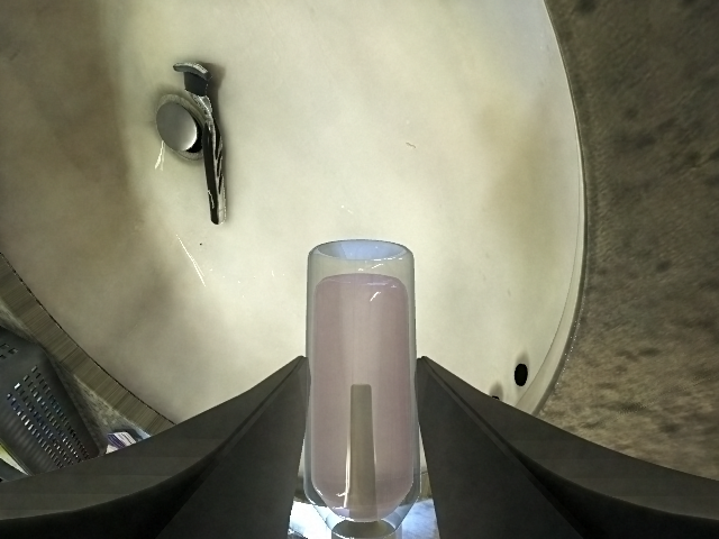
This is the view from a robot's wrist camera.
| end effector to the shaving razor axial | 0.225 m |
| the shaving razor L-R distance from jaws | left: 0.111 m |
